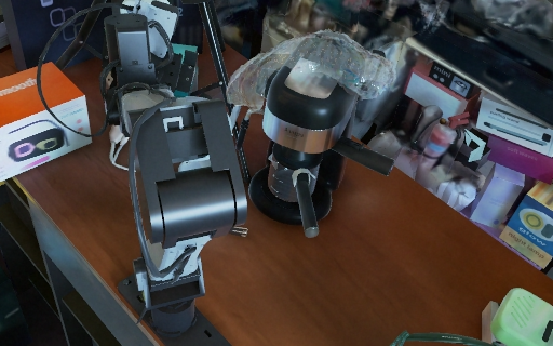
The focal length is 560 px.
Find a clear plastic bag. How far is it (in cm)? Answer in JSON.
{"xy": [311, 48], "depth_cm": 84.1}
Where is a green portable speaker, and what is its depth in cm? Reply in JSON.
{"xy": [446, 337], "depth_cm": 75.1}
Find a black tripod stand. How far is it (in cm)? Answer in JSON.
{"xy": [212, 32], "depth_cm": 94.5}
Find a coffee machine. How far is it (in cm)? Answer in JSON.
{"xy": [292, 180], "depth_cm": 95.9}
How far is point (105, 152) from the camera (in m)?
1.074
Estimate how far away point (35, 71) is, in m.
1.038
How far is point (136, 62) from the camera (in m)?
0.742
